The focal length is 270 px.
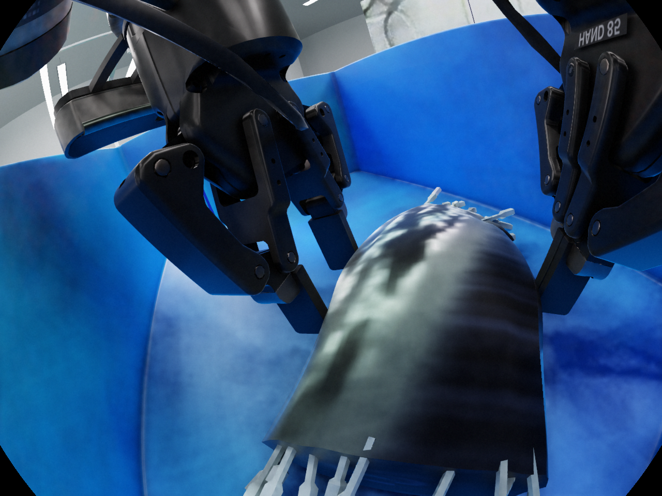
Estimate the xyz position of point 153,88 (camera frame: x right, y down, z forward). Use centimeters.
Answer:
(-6.8, -6.2, 7.3)

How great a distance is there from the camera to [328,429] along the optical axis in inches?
2.45

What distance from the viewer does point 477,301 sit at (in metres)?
0.080

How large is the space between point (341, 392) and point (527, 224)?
0.656 feet

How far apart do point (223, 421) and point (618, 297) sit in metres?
0.234

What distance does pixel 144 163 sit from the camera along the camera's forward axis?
5.4 cm

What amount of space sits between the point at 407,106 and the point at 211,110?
227 mm

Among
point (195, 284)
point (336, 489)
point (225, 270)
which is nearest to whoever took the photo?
point (336, 489)

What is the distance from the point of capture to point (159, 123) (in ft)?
0.476

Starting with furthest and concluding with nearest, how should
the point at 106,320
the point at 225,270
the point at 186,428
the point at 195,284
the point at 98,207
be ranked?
the point at 195,284 → the point at 98,207 → the point at 106,320 → the point at 186,428 → the point at 225,270

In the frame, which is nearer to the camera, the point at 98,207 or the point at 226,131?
the point at 226,131

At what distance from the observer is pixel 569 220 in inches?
2.70

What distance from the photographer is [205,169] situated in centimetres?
9.3

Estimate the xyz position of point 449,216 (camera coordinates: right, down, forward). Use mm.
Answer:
(72, -19, 151)

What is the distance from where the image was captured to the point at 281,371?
0.128 meters

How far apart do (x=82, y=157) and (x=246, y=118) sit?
18.7 cm

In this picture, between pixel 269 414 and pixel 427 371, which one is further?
pixel 269 414

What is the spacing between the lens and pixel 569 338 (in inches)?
3.52

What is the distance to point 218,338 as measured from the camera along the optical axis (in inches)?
6.31

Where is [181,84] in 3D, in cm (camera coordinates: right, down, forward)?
(-5.2, -5.6, 6.9)

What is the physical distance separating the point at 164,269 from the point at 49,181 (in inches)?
7.77

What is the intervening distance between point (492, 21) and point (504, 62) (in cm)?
3.2

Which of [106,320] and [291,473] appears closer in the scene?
[291,473]
